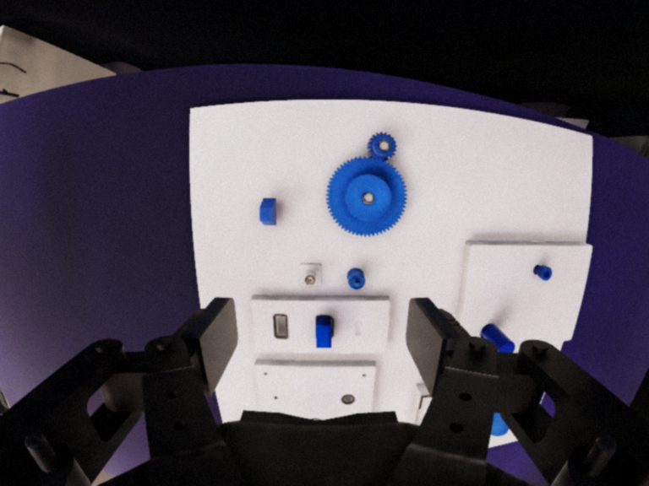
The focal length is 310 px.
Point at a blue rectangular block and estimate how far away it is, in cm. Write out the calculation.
Pixel: (325, 334)
Opposite edges: (323, 316), (323, 347)
Span in the image = 347 − 316 = 31 px
True span ≈ 2.5 cm
Distance from the camera = focal length × true span ÷ span in the image = 310 × 2.5 ÷ 31 = 25.0 cm
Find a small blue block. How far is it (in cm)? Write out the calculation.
Pixel: (264, 218)
Opposite edges: (267, 198), (267, 225)
Span in the image = 225 − 198 = 27 px
True span ≈ 2.0 cm
Distance from the camera = focal length × true span ÷ span in the image = 310 × 2.0 ÷ 27 = 23.0 cm
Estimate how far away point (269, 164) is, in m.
0.236
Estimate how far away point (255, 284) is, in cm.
25.7
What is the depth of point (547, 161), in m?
0.230
